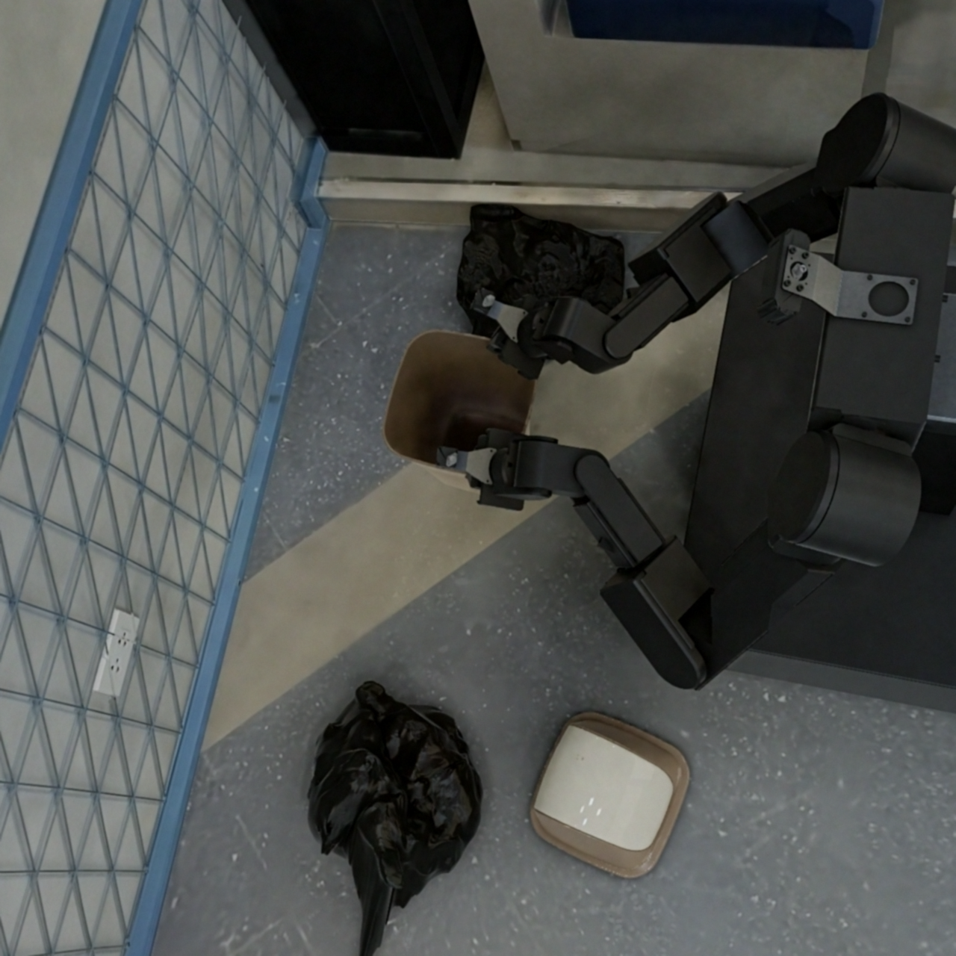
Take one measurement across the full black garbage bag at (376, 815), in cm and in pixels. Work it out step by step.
Real size ≈ 26.2 cm
Edges: (315, 839), (479, 775)
Size in the image = √((479 - 315)² + (839 - 775)²) = 176 px
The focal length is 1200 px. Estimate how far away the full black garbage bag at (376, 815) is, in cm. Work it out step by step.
Distance = focal length · real size / size in the image = 1200 · 26.2 / 176 = 178.6 cm
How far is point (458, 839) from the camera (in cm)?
176.8
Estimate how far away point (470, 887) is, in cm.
183.7
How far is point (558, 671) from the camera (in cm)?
191.1
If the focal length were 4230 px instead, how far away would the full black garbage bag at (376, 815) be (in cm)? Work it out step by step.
Distance = focal length · real size / size in the image = 4230 · 26.2 / 176 = 629.7 cm
